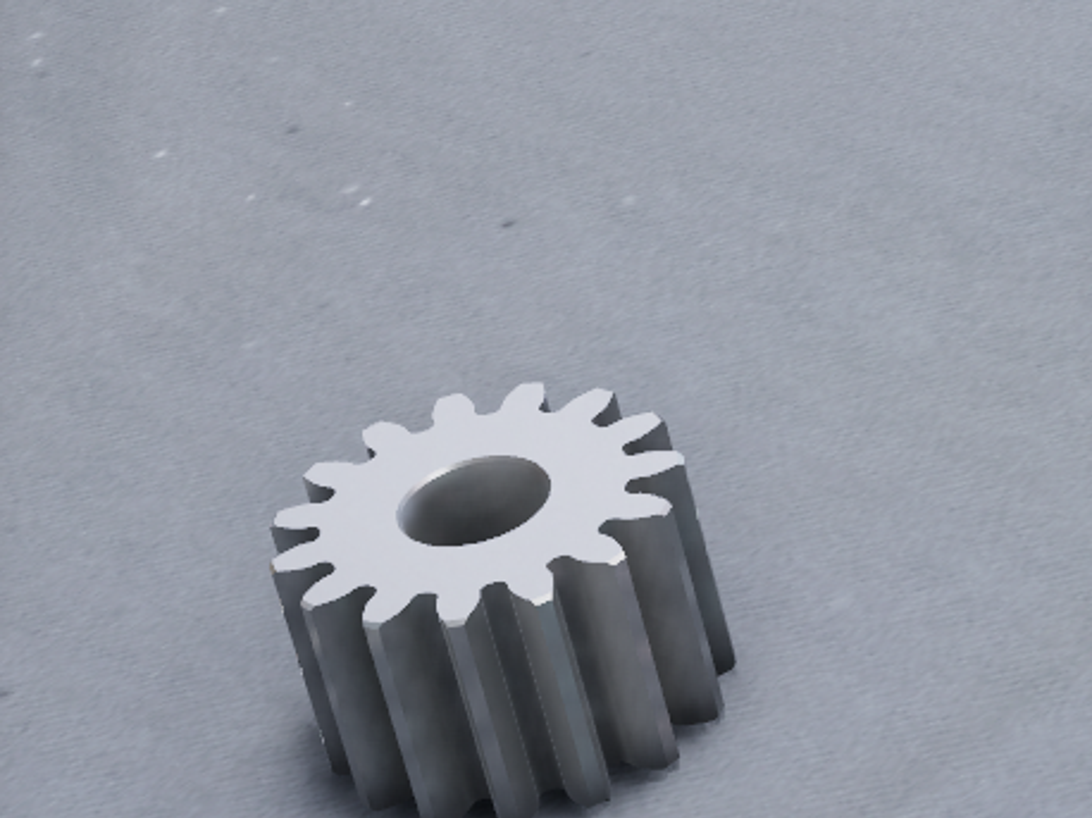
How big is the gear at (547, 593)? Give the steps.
Real size ≈ 4.2 cm
Opposite edges: (298, 660), (707, 551)
Apparent size = √((707 − 298)² + (660 − 551)²) = 423 px
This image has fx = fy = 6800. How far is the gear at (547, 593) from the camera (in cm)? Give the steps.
Depth = focal length × real size ÷ apparent size = 6800 × 4.2 ÷ 423 = 67.5 cm
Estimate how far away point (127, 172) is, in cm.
80.0
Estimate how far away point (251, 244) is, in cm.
78.0
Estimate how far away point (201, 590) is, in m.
0.721
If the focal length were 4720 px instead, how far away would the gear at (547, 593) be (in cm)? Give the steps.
Depth = focal length × real size ÷ apparent size = 4720 × 4.2 ÷ 423 = 46.9 cm
